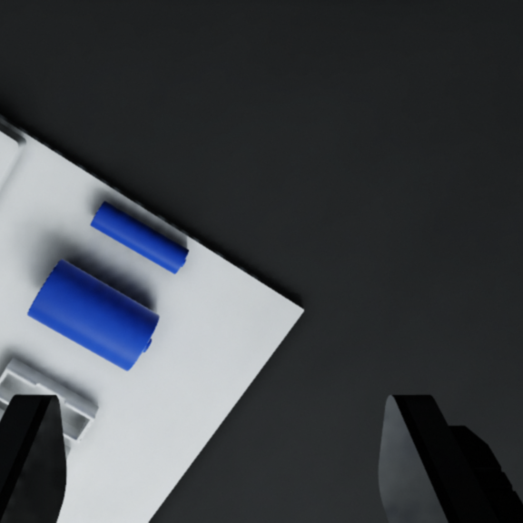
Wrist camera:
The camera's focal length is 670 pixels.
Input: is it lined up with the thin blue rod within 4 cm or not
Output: no
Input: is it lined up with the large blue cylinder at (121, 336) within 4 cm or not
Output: no
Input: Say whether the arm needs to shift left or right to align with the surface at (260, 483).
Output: right
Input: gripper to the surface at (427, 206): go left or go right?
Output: right
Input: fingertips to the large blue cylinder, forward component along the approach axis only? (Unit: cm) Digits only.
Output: 19.1
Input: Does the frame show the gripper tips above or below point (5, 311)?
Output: below
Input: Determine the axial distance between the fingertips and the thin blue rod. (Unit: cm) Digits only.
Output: 21.4
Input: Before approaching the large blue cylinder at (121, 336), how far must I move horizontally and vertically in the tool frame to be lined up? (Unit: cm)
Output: left 4.8 and down 8.6
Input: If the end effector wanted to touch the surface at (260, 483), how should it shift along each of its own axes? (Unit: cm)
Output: right 2.4, down 20.0 and forward 21.6
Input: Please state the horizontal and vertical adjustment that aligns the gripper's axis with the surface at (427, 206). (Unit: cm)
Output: right 10.7 and down 3.5
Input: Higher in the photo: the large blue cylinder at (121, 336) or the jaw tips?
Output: the large blue cylinder at (121, 336)
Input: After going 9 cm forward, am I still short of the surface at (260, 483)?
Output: yes
